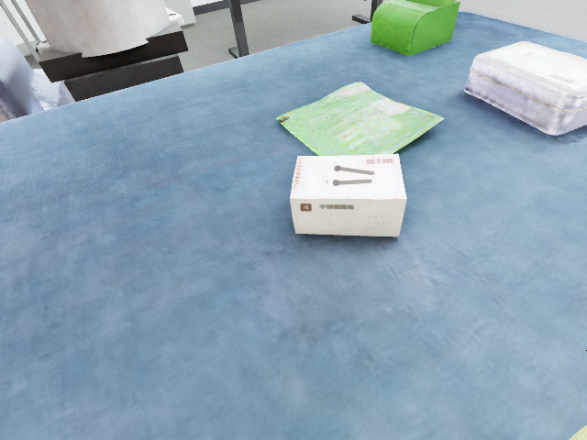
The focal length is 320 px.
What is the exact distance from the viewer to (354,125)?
9.43 inches

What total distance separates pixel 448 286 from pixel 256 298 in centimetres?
9.3

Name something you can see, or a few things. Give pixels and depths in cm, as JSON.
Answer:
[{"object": "small white box", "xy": [347, 198], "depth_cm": 15.7}, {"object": "green packet", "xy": [371, 124], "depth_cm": 23.7}]

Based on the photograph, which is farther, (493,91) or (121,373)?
(493,91)

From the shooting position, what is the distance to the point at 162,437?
11.9 centimetres

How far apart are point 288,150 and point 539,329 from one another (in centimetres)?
18.1

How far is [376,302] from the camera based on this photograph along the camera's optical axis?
0.149 metres

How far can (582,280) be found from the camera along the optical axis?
147 mm

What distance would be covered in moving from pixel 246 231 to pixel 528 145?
0.662 feet

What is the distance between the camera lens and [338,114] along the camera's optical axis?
0.255m

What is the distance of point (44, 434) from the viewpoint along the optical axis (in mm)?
124

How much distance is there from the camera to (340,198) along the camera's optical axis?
15.7 centimetres

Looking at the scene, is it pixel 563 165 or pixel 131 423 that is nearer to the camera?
pixel 131 423

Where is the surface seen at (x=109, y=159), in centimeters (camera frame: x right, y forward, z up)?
(-14.8, 25.3, 4.8)

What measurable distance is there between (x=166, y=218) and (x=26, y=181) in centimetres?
13.6

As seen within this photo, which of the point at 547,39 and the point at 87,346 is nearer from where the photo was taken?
the point at 87,346

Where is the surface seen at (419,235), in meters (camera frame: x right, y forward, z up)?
(0.069, 0.173, -0.008)

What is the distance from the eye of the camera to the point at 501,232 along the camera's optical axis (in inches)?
6.68
